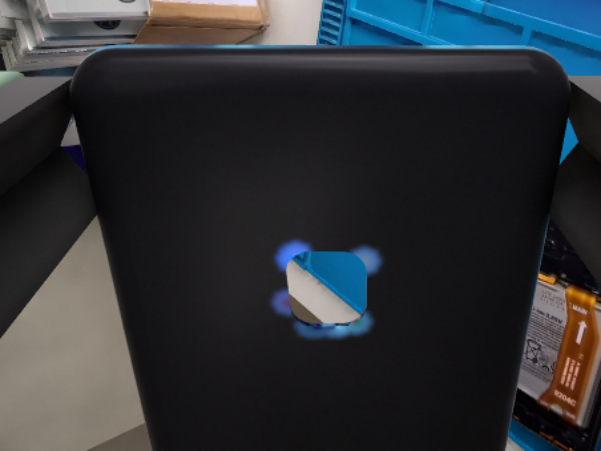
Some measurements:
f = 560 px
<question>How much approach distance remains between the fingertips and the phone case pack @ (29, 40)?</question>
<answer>0.332 meters</answer>
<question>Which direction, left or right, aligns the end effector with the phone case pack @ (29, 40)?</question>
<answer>left</answer>
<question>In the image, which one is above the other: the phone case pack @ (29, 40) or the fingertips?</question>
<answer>the phone case pack @ (29, 40)</answer>
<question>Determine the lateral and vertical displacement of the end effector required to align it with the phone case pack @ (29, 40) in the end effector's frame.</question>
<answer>left 0.219 meters, down 0.050 meters</answer>
